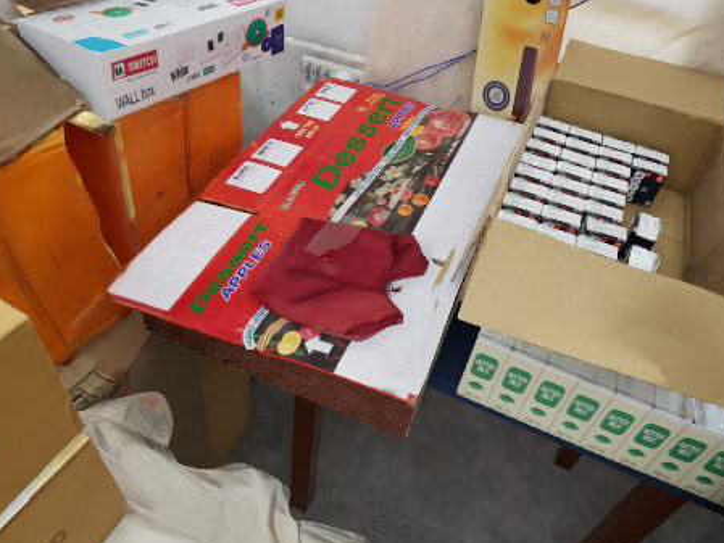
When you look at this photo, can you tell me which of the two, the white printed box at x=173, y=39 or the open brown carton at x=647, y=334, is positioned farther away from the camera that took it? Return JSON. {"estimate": "white printed box"}
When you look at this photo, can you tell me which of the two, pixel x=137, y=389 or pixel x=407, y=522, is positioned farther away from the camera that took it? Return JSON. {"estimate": "pixel x=407, y=522"}
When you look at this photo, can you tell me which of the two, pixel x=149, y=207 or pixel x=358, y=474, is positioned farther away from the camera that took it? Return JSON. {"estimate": "pixel x=358, y=474"}
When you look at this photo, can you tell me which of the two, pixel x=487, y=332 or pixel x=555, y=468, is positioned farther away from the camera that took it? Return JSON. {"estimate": "pixel x=555, y=468"}
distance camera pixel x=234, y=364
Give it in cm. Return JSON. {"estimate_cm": 72.1}
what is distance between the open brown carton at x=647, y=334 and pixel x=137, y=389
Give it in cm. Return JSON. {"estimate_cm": 67.9}
